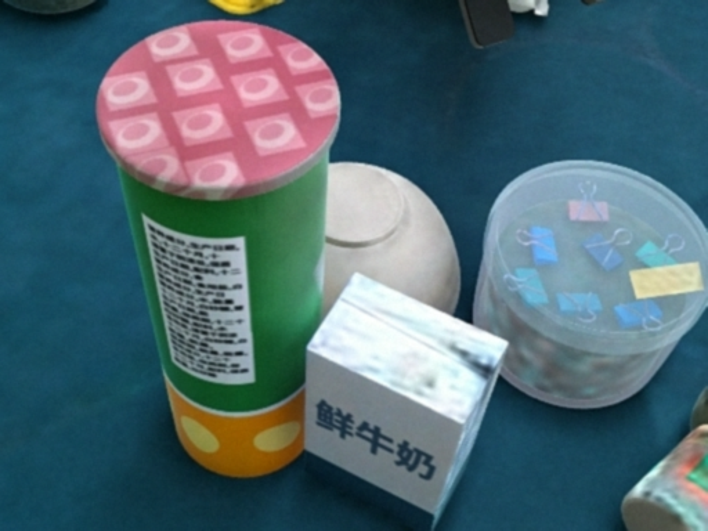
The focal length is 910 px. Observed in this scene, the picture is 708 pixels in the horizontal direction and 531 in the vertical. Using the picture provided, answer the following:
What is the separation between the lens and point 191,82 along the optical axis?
27.3 centimetres

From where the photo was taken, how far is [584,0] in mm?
355

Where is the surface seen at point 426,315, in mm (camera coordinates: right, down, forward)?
(27, 19, 336)

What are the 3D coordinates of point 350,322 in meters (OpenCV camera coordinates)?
(-0.001, 0.021, 0.333)

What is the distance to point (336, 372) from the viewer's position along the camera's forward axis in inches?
12.88

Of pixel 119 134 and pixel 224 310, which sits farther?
pixel 224 310

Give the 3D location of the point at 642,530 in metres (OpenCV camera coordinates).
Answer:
(0.119, 0.109, 0.376)

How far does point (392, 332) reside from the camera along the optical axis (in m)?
0.331

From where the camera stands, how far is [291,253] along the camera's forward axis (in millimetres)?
291

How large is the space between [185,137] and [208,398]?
5.05 inches

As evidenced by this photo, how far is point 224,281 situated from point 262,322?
1.15 inches

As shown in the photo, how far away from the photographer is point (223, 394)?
34.7cm

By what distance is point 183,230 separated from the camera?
270 mm

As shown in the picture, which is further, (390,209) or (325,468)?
(390,209)

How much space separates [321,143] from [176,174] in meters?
0.042

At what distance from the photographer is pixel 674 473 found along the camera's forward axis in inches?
14.49

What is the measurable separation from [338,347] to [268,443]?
8.0 cm

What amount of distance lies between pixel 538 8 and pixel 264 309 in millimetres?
378

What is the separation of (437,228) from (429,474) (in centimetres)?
13.8

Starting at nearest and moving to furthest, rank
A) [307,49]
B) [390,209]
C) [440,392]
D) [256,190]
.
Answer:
[256,190] < [307,49] < [440,392] < [390,209]

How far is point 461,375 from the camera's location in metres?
0.322

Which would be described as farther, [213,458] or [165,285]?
[213,458]

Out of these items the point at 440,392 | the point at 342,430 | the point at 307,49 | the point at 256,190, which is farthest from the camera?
the point at 342,430
